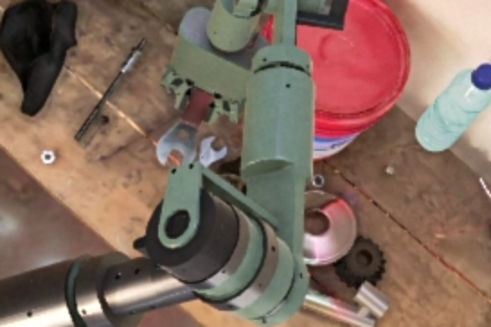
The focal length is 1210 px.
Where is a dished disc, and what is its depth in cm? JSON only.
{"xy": [322, 254], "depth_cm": 159.8}
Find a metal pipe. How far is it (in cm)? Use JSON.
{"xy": [349, 315], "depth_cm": 157.3}
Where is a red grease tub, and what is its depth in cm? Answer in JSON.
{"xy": [342, 133], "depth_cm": 154.4}
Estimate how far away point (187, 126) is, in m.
1.444
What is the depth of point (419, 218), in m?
1.679
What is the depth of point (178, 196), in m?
0.912
